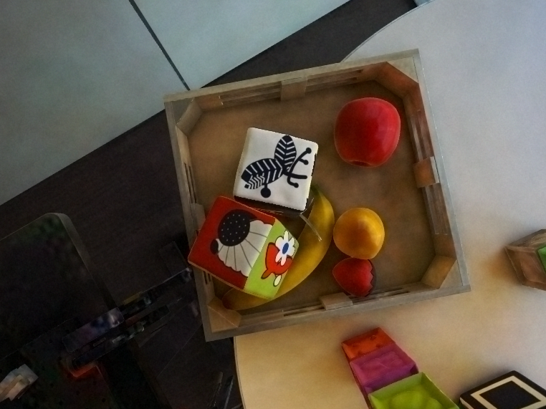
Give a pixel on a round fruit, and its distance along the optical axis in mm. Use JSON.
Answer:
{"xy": [356, 236], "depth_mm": 373}

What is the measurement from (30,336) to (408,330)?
0.503 m

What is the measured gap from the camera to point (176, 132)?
39.2cm

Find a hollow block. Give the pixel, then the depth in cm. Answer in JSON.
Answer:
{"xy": [532, 278], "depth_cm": 41.2}

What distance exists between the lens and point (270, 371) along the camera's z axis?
0.429m

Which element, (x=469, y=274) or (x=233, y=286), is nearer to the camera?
(x=233, y=286)

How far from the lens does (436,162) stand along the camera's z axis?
1.274ft

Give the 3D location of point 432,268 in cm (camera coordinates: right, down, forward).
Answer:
(19.4, 7.8, 41.9)

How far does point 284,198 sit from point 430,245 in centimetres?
20.9

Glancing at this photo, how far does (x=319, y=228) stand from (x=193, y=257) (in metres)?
0.146

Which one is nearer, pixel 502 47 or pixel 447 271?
pixel 447 271

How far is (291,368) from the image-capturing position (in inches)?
16.91

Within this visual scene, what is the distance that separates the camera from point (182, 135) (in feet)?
1.368

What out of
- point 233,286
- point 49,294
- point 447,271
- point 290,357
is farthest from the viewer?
point 49,294

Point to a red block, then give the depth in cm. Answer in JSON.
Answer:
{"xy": [369, 345], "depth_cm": 40.1}

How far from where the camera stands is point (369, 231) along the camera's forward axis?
373 mm

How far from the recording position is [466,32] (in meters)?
0.453

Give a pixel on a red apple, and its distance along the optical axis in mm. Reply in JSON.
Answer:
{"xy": [372, 136], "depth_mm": 364}

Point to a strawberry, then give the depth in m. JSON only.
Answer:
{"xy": [363, 280], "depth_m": 0.390}

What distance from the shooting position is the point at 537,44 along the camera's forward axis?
17.78 inches

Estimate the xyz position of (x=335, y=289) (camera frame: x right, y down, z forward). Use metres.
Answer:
(0.078, 0.106, 0.429)

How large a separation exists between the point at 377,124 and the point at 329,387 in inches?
12.62
